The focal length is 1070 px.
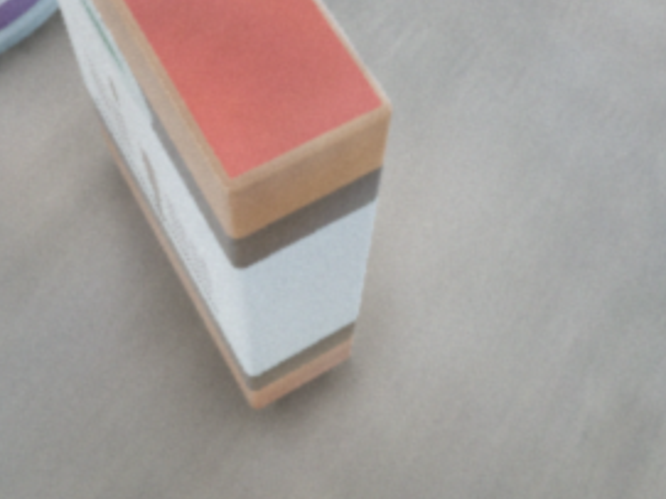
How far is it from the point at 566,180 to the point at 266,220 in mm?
85

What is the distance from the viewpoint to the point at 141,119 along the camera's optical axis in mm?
108

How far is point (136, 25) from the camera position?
88mm

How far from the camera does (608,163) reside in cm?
16.6

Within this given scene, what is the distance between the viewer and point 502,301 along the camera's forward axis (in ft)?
0.515

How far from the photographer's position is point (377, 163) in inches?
3.69

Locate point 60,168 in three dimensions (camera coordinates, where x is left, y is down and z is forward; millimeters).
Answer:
(40, -12, 162)

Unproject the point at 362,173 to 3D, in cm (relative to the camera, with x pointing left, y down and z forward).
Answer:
(-0.3, -0.7, 9.4)

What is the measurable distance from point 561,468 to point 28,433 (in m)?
0.071

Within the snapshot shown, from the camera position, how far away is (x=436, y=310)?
15.6cm

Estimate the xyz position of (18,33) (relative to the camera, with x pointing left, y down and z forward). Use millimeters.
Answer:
(48, -34, 167)

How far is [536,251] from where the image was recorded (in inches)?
6.29

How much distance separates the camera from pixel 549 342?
155mm

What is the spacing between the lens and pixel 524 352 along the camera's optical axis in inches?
6.07
